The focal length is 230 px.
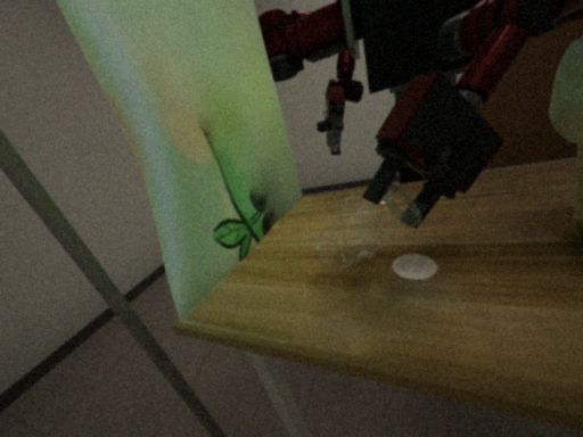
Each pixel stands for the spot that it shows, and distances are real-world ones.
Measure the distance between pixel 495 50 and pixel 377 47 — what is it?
42.4 centimetres

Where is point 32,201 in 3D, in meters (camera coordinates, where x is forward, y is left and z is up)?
(0.294, 0.326, 0.021)

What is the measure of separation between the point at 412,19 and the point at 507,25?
396 mm

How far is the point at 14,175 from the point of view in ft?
0.921

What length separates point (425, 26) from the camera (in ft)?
1.856

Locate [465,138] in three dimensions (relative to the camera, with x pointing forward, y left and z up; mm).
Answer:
(297, -221, 102)

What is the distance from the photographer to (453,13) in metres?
0.540

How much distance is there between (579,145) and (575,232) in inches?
5.18

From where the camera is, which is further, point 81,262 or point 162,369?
point 162,369

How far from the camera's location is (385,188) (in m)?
0.303

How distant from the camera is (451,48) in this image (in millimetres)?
356

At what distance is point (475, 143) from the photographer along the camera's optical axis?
11.98 inches

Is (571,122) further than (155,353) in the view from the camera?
No

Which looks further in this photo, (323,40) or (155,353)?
(323,40)

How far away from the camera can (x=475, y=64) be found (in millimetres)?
286

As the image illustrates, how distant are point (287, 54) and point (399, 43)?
1.077 feet

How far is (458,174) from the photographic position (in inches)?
10.94
